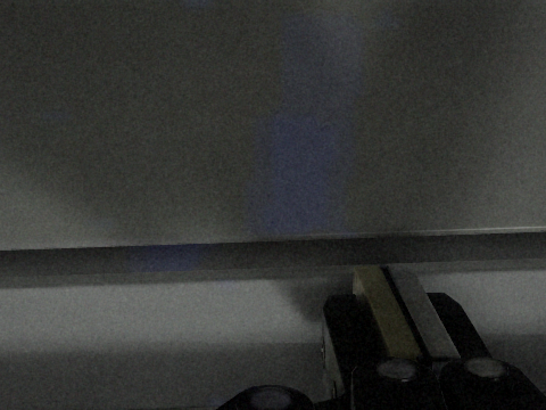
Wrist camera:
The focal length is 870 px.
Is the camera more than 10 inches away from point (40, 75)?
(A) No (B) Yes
(A) No
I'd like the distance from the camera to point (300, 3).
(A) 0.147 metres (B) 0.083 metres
(A) 0.147 metres
